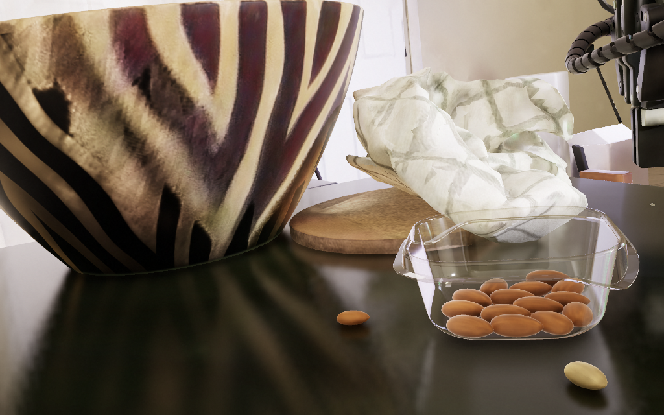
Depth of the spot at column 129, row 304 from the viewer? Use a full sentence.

The photo places the spot at column 129, row 304 at a depth of 13.7 in.

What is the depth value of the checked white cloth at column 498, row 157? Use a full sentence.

The depth of the checked white cloth at column 498, row 157 is 16.6 in.

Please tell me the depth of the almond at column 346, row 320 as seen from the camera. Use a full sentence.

In camera coordinates, the almond at column 346, row 320 has a depth of 10.9 in.

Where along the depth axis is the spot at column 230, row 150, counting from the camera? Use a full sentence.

The camera's distance to the spot at column 230, row 150 comes out to 14.3 in.

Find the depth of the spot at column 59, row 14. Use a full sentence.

From the viewpoint of this photo, the spot at column 59, row 14 is 11.9 in away.

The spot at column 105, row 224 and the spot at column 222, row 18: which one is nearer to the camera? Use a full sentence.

Between the spot at column 105, row 224 and the spot at column 222, row 18, the one closer to the camera is the spot at column 222, row 18.

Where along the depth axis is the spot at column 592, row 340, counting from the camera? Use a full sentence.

The spot at column 592, row 340 is at a depth of 9.4 in.

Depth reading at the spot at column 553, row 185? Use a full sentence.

From where the picture was taken, the spot at column 553, row 185 is about 13.5 in away.

